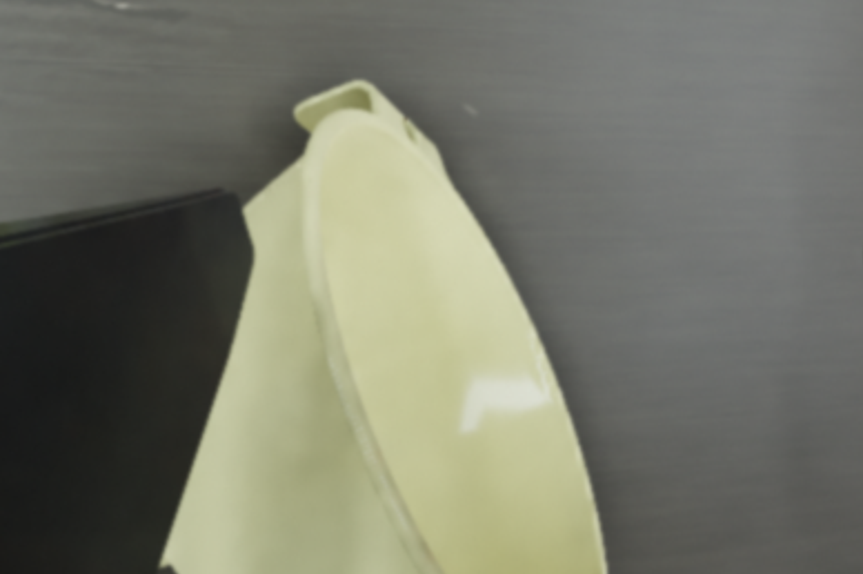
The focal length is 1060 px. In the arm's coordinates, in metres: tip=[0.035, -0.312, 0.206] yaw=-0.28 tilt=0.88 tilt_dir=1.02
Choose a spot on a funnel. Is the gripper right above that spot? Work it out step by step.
Funnel: at (394, 372)
Where the gripper would land: (387, 219)
Error right in the picture ≈ 0.004 m
Error up in the picture ≈ -0.037 m
Picture right, in the arm's axes = (cos(yaw), sin(yaw)) = (cos(-0.28), sin(-0.28)) = (0.961, -0.276)
Picture up, in the arm's axes = (-sin(yaw), cos(yaw)) = (0.276, 0.961)
Move = error right × picture right + error up × picture up = 0.004 × (0.961, -0.276) + (-0.037) × (0.276, 0.961) = (-0.006, -0.037) m
New position = tip + move = (0.035, -0.312) + (-0.006, -0.037) = (0.029, -0.349) m
Length of the move = √((-0.006)² + (-0.037)²) = 0.037 m
Lined up (within 0.02 m)? 0.037 ≥ 0.02, so no
